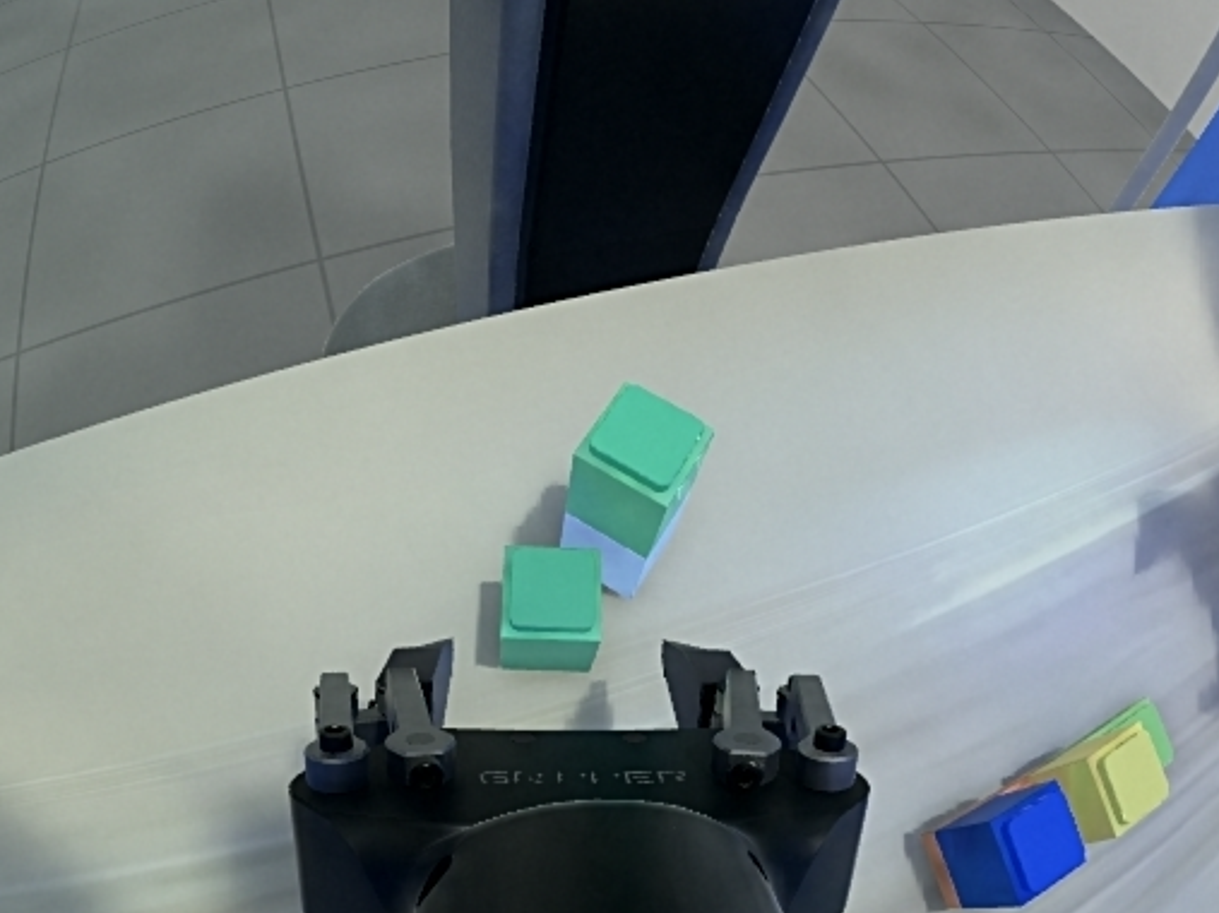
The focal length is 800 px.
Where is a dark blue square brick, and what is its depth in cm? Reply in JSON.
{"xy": [999, 849], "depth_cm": 20.0}
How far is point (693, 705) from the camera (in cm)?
17.8
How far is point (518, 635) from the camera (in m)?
0.25
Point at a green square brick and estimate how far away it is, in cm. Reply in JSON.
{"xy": [549, 604], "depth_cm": 24.6}
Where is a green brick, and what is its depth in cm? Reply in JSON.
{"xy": [650, 460], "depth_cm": 22.4}
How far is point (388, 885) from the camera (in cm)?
10.1
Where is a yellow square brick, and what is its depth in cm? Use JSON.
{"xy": [1109, 765], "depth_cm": 20.4}
